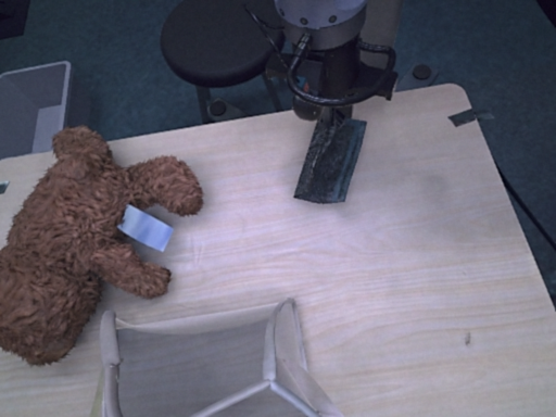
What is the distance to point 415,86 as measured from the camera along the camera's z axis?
116.0 cm

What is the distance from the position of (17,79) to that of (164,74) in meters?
0.526

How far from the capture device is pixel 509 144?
1.199 m

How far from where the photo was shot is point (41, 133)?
143.0 cm

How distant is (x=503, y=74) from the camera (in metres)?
1.309

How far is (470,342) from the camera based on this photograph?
439 millimetres

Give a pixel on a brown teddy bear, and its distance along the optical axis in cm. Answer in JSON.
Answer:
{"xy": [49, 279], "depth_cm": 41.7}

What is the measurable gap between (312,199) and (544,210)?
37.55 inches

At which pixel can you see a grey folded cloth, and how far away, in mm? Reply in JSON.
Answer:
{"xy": [320, 166], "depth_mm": 545}

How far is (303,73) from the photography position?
340 mm

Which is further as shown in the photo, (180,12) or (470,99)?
(470,99)

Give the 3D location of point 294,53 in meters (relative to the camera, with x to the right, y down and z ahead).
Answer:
(0.014, -0.128, 0.300)

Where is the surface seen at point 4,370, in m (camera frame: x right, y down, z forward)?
(-0.365, 0.217, 0.486)

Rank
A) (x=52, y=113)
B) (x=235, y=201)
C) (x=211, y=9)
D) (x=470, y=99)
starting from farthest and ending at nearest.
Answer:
(x=52, y=113), (x=470, y=99), (x=211, y=9), (x=235, y=201)

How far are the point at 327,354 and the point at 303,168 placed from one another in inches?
10.06

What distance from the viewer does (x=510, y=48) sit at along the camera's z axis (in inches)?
53.15

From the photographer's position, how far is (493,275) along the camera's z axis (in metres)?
0.466

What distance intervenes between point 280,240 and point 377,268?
0.137 m

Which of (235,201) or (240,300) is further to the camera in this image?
(235,201)
